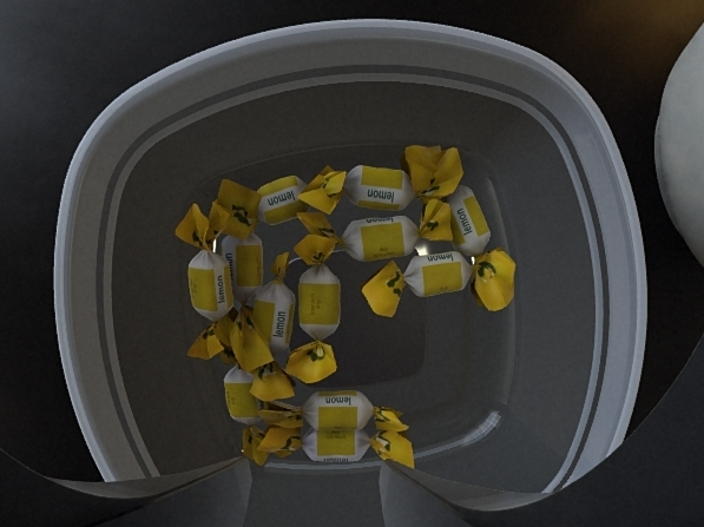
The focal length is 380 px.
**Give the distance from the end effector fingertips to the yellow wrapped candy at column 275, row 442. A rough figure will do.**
1 in.

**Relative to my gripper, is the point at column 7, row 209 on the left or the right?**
Left.

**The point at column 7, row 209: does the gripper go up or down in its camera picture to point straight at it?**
Up.

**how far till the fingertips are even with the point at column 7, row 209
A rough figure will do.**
3 in.

